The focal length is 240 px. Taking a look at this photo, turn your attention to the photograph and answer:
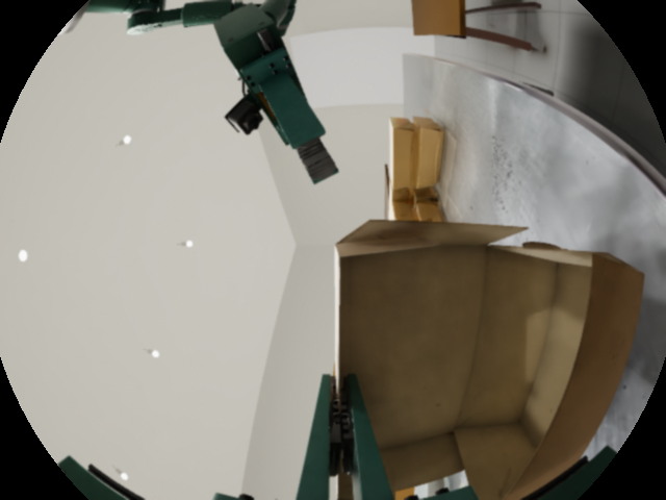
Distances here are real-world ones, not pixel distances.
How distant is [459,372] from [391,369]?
1.97 inches

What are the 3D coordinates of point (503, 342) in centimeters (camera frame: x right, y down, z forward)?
(10.8, 5.9, 11.9)

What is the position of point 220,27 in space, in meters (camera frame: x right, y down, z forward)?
(-0.101, -0.199, 0.132)

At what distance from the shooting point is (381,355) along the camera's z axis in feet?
0.397

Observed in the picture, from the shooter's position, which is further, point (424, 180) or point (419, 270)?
point (424, 180)

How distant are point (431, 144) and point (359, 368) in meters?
0.455

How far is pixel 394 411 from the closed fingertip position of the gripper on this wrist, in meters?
0.049

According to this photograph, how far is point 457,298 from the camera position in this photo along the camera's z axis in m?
0.124

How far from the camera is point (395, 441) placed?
0.126 meters

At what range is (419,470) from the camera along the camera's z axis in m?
0.100

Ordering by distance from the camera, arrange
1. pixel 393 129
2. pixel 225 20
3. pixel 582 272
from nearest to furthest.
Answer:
1. pixel 582 272
2. pixel 225 20
3. pixel 393 129

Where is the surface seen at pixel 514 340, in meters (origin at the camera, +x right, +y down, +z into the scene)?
(0.116, 0.057, 0.116)

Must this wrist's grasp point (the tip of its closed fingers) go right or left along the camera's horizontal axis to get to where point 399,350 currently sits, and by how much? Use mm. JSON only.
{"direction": "right", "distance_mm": 33}

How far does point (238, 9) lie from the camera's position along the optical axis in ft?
0.446

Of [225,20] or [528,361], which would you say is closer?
[528,361]

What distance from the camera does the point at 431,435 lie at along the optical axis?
129mm

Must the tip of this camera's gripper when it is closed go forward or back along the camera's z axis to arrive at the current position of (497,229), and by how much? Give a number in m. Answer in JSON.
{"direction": "back", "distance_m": 0.019}

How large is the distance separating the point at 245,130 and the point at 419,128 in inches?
14.02

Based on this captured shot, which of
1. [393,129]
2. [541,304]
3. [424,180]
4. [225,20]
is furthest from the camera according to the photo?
[424,180]

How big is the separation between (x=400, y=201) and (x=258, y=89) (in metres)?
0.439

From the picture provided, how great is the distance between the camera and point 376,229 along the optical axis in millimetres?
88

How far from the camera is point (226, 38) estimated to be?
12.4 cm

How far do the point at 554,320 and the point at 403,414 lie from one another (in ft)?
0.374

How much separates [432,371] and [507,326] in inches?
2.19

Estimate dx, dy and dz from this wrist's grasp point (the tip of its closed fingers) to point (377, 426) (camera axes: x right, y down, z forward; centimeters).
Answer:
(2.5, 4.0, 1.7)

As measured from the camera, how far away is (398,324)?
12.1 centimetres

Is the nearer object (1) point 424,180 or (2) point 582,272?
(2) point 582,272
